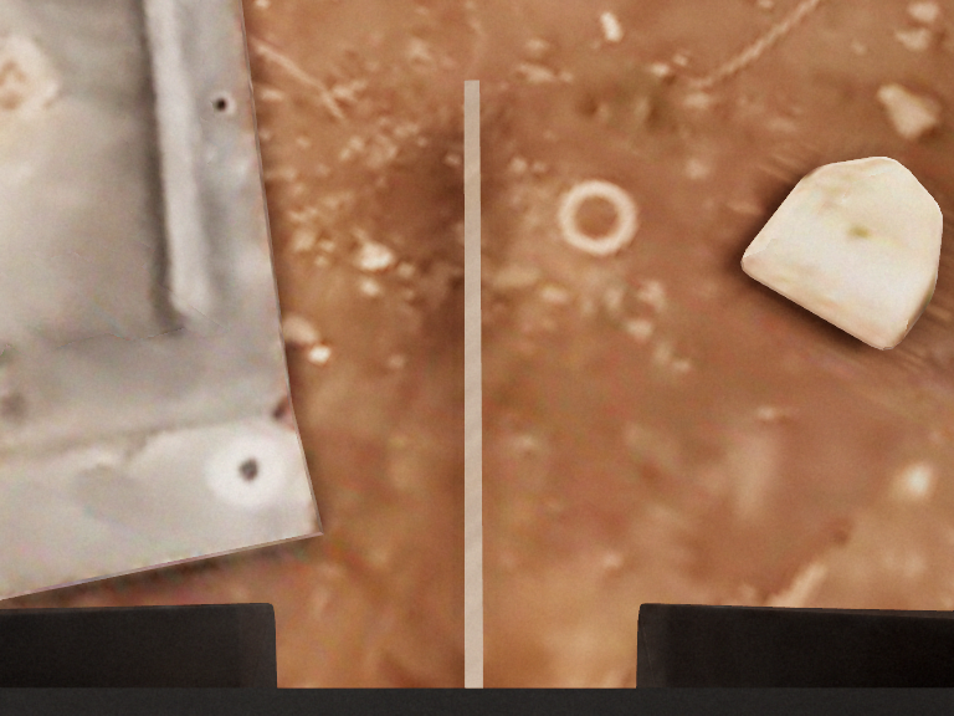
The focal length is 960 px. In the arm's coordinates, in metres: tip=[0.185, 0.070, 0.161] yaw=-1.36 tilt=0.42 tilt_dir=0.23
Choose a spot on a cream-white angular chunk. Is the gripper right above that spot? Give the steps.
Cream-white angular chunk: pixel (846, 239)
Spot straight below the gripper: (466, 652)
Gap right in the image ≈ 0.074 m
Gap up in the image ≈ 0.078 m
Image right, in the arm's axes = (cos(yaw), sin(yaw)) = (cos(-1.36), sin(-1.36)) = (0.209, -0.978)
Image up, in the arm's axes = (-sin(yaw), cos(yaw)) = (0.978, 0.209)
Move = gap right × image right + gap up × image up = 0.074 × (0.209, -0.978) + 0.078 × (0.978, 0.209) = (0.092, -0.056) m
Target = tip + move = (0.185, 0.070) + (0.092, -0.056) = (0.277, 0.014) m
Distance to move = √(0.092² + (-0.056)²) = 0.108 m
Lined up (within 0.02 m)? 0.108 ≥ 0.02, so no
